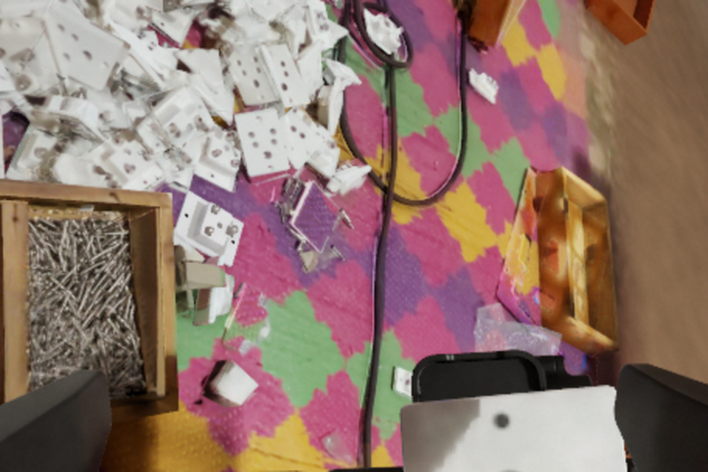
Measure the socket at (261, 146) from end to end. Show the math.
Real size ~ 5.4 cm
Edge pixels: (253, 112), (268, 173)
Apparent size = sqrt((268 - 253)**2 + (173 - 112)**2) = 63 px
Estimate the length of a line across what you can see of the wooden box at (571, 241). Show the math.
Real size ~ 25.4 cm
Edge pixels: (566, 169), (581, 350)
Apparent size = sqrt((581 - 566)**2 + (350 - 169)**2) = 182 px
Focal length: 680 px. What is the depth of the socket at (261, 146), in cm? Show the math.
Depth = focal length * real size / apparent size = 680 * 5.4 / 63 = 58.3 cm
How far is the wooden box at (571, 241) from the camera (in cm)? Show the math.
Depth = focal length * real size / apparent size = 680 * 25.4 / 182 = 94.9 cm
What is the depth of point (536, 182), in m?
0.975
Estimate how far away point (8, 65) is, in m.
0.453
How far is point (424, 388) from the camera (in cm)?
25.0
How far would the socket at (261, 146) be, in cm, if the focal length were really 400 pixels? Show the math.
Depth = focal length * real size / apparent size = 400 * 5.4 / 63 = 34.3 cm
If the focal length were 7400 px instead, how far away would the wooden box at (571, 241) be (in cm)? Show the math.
Depth = focal length * real size / apparent size = 7400 * 25.4 / 182 = 1032.7 cm
